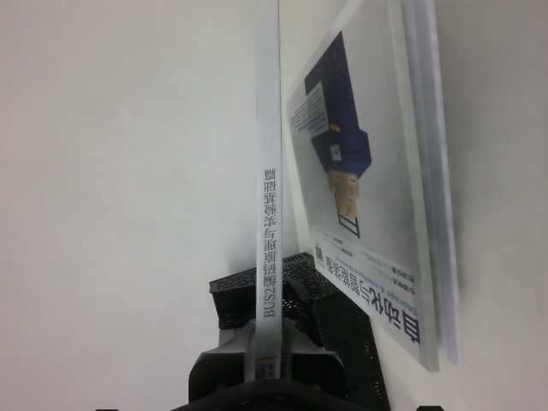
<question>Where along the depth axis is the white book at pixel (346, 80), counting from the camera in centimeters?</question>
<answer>about 18.1 cm</answer>
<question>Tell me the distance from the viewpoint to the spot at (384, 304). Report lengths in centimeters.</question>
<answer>about 20.4 cm</answer>
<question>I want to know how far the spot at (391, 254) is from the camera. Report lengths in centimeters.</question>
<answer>about 17.9 cm</answer>
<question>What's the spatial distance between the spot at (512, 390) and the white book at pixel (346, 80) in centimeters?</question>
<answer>about 29.0 cm</answer>
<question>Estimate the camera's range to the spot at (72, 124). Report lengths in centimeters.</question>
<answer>about 41.3 cm</answer>
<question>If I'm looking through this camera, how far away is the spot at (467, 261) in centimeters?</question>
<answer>about 18.4 cm</answer>
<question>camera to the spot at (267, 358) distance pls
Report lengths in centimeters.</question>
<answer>about 11.4 cm</answer>
